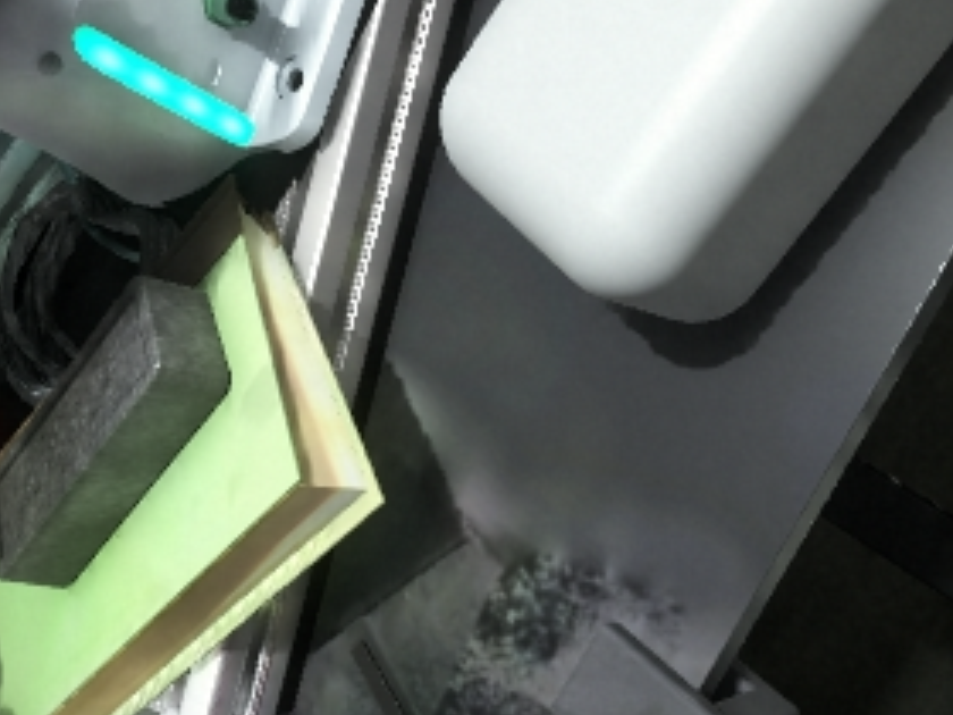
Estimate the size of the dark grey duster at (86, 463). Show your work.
Real size ≈ 13.3 cm
Edges: (1, 581), (207, 298)
Size in the image = sqrt((207 - 1)^2 + (581 - 298)^2) = 350 px
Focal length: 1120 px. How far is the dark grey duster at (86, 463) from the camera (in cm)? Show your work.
Distance from the camera = focal length * real size / size in the image = 1120 * 13.3 / 350 = 42.6 cm
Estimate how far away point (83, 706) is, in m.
0.437
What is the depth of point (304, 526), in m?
0.385
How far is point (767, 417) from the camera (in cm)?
38.2
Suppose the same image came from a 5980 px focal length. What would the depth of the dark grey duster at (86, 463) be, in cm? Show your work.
Distance from the camera = focal length * real size / size in the image = 5980 * 13.3 / 350 = 227.2 cm
